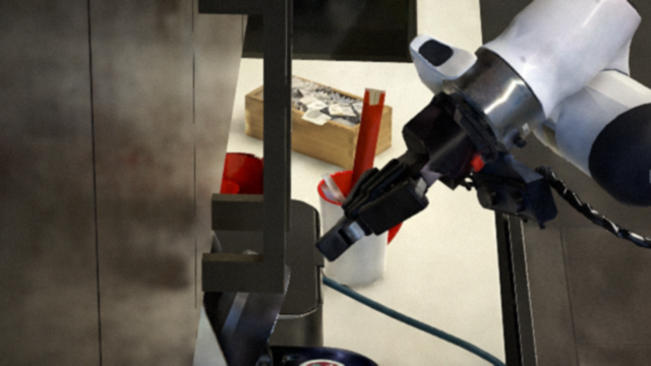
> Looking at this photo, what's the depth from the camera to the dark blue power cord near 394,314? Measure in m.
The dark blue power cord near 394,314 sits about 2.54 m away.
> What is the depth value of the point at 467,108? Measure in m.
I'd estimate 2.02 m.
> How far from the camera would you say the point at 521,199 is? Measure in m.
Maybe 2.03 m.
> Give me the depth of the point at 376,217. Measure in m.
It's roughly 1.99 m from the lens.
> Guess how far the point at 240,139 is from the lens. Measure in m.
It's about 3.06 m away.
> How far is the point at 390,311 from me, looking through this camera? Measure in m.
2.54 m or so.
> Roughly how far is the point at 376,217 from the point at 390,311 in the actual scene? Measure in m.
Around 0.56 m.
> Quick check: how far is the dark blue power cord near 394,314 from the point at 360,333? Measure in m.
About 0.10 m apart.
